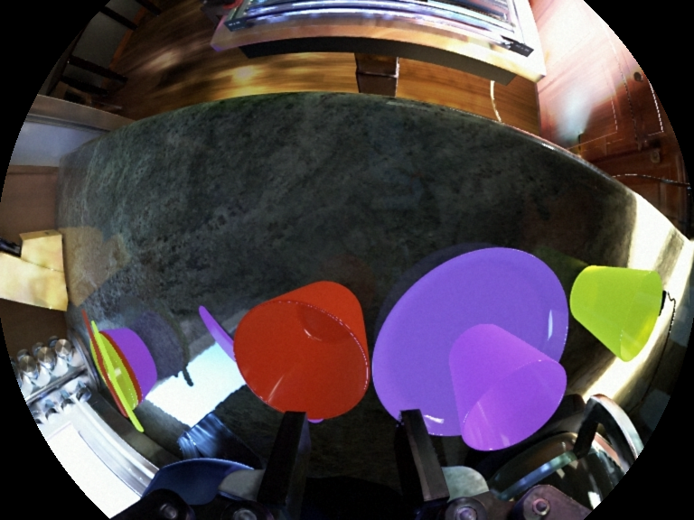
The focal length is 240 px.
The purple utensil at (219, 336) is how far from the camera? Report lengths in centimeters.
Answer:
21.7 cm
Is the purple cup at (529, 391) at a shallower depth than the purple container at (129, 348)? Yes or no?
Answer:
yes
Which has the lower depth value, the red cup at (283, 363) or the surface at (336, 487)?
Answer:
the red cup at (283, 363)
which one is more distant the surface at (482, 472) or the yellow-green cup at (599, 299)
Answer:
the surface at (482, 472)
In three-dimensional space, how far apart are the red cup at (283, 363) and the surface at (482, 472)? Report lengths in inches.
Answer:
11.0 in
